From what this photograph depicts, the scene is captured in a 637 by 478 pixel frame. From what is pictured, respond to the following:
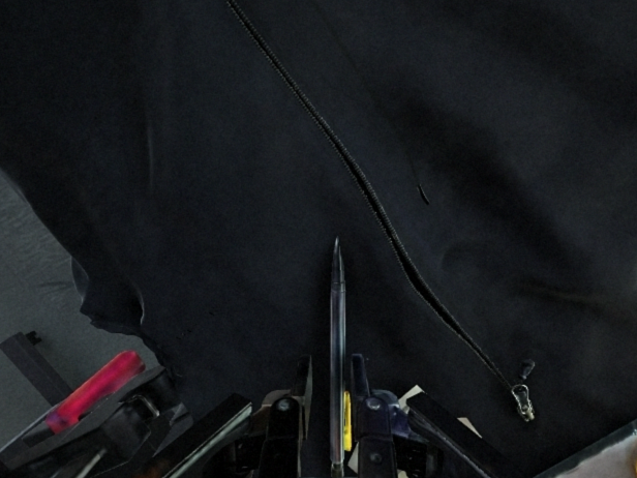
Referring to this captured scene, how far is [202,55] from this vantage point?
0.461 feet

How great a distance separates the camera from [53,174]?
6.56 inches

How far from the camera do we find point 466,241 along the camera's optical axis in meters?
0.16

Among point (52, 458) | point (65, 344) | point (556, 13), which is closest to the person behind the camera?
point (556, 13)

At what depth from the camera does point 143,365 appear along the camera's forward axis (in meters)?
0.25

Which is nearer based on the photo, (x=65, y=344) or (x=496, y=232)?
(x=496, y=232)

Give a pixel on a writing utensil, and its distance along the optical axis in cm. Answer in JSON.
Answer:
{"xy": [337, 428], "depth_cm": 17.4}

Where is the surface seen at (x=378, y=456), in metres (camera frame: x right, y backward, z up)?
(0.019, -0.096, -0.068)

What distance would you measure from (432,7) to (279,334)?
180mm

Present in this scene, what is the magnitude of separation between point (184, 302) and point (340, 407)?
105 millimetres

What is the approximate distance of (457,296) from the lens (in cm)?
16.6

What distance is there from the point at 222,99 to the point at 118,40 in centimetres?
5.1

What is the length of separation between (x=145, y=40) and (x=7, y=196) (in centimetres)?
113.1

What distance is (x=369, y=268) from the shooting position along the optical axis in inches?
6.42

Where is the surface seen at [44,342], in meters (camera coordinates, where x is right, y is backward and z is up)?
(-0.846, -1.024, -0.325)

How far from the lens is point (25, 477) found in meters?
0.15

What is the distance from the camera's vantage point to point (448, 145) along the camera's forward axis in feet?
0.49

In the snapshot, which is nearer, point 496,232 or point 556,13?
point 556,13
